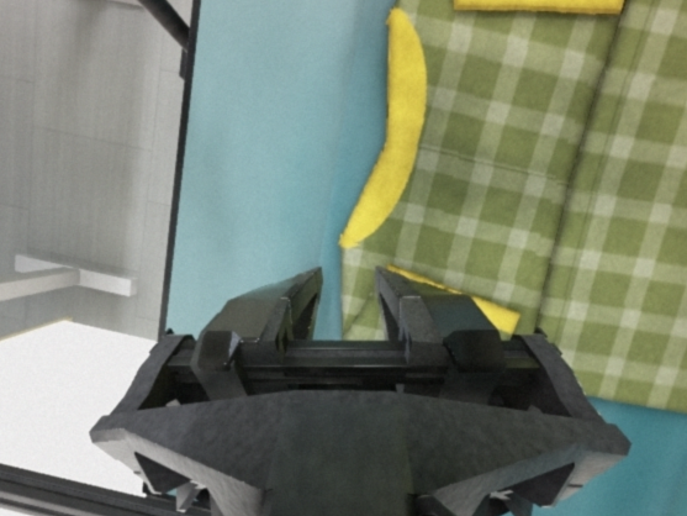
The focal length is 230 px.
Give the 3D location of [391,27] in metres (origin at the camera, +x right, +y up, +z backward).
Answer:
(0.034, 0.164, -0.162)

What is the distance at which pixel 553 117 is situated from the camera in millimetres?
165

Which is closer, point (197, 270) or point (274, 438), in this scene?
point (274, 438)

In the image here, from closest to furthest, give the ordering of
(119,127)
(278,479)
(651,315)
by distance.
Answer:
(278,479), (651,315), (119,127)

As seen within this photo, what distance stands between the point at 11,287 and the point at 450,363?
1327 millimetres

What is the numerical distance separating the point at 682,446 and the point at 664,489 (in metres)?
0.043

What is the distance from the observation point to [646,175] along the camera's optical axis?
164 millimetres

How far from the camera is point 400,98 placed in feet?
0.552

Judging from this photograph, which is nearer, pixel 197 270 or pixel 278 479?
pixel 278 479

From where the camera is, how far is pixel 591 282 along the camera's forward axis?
0.176m

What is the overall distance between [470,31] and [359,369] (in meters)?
0.229

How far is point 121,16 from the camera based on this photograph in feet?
2.785

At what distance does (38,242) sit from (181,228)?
1.404 meters

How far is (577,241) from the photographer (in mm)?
172

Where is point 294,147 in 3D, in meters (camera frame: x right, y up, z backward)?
(-0.039, 0.088, -0.183)

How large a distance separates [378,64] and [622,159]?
7.39 inches

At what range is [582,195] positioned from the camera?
167mm

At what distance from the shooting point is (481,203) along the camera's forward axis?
0.577 ft

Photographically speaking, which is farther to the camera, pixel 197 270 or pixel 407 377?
pixel 197 270

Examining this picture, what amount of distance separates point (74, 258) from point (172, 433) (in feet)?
4.729

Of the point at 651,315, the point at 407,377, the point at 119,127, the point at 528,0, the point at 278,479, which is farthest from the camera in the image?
the point at 119,127

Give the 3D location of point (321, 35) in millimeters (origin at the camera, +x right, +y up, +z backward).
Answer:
(-17, 167, -170)

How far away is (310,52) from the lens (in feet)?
0.565
